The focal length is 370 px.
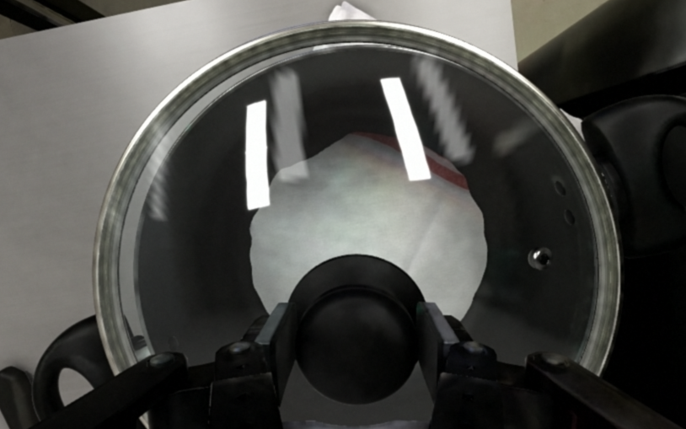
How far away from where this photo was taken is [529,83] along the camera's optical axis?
15.6 centimetres

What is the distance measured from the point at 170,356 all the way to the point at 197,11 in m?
0.284

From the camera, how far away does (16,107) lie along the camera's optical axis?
31.3 cm

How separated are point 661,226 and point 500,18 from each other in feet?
0.617

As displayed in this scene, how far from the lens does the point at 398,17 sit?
0.289 m

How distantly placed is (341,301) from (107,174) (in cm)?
27.4

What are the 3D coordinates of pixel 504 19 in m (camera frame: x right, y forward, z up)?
(0.122, 0.284, 0.144)

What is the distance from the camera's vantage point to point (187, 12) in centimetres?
29.7

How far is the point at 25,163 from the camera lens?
31.7 cm

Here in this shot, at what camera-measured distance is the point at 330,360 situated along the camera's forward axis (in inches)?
4.95

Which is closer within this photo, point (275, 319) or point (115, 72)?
point (275, 319)

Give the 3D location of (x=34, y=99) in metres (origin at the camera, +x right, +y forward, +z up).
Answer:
(-0.241, 0.311, 0.089)

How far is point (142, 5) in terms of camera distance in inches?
47.14

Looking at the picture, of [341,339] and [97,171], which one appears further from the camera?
[97,171]

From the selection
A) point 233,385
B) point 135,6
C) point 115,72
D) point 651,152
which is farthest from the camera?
point 135,6

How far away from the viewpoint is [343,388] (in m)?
0.128

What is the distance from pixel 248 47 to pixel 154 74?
0.183 metres
